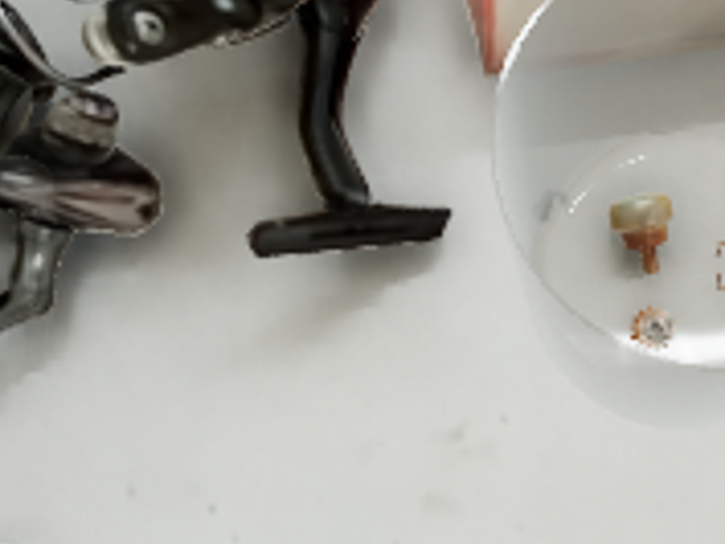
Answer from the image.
Weighing the spot at (190,284) against the spot at (243,14) for camera distance, the nearer is the spot at (243,14).
Looking through the camera, the spot at (440,239) is about twenty-seven centimetres away.
From the camera's viewpoint, the farther of the spot at (493,533) and the spot at (210,243) is the spot at (210,243).
Looking through the camera, the spot at (309,390) is about twenty-seven centimetres away.
The camera sees the spot at (165,402) at a depth of twenty-eight centimetres.
The Euclidean distance from the spot at (440,239) to the spot at (165,402) measures eight centimetres.
